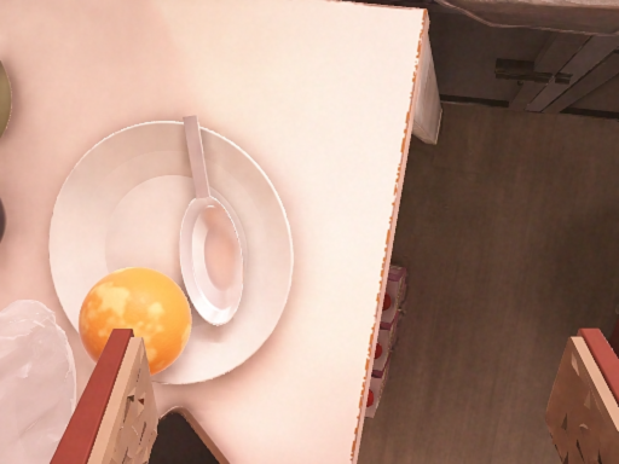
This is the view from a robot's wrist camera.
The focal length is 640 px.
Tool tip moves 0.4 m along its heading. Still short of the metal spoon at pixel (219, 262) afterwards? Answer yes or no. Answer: no
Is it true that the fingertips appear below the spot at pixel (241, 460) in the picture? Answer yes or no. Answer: No.
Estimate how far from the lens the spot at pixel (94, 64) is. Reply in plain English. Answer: The depth is 0.49 m.
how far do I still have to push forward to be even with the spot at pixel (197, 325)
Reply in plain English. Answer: Looks like 0.28 m.
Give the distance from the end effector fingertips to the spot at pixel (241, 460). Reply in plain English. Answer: Looks like 0.40 m.
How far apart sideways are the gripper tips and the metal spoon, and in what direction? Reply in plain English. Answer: Roughly 0.07 m to the left.
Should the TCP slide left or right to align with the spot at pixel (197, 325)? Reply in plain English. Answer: The spot at pixel (197, 325)? left.
